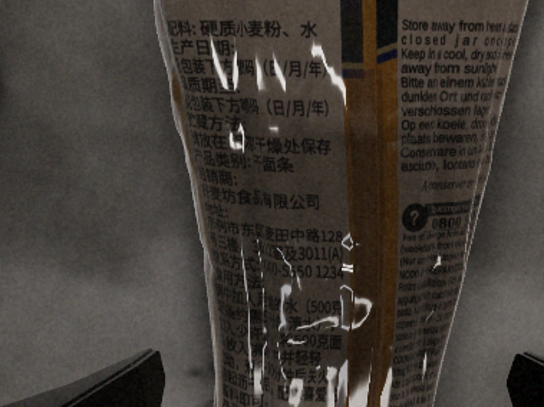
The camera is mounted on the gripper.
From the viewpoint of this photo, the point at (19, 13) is 14.4 cm away.
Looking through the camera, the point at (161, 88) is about 14.8 cm away.
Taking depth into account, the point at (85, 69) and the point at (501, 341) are 13.2 cm apart.
